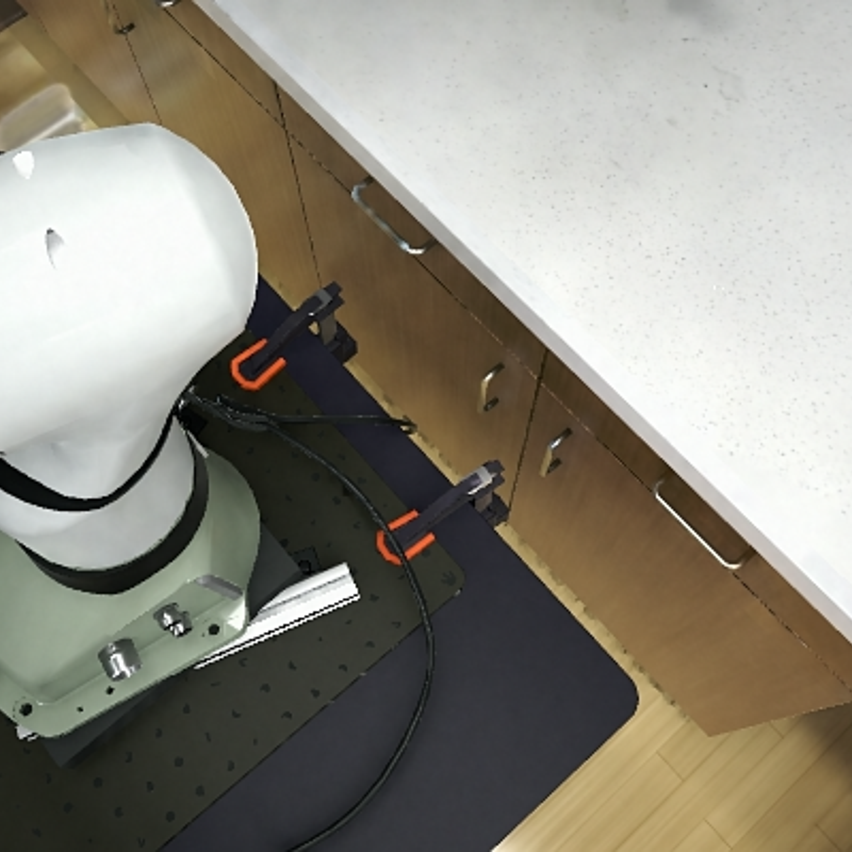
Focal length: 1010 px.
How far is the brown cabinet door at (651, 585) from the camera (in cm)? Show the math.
Real size ≈ 42.9 cm
Opposite edges: (524, 458), (783, 717)
Size in the image = √((783 - 524)² + (717 - 458)²) = 366 px
Depth = focal length × real size / size in the image = 1010 × 42.9 / 366 = 118.4 cm
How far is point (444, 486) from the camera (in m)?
0.788
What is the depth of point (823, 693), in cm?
100.8
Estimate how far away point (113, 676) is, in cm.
63.1
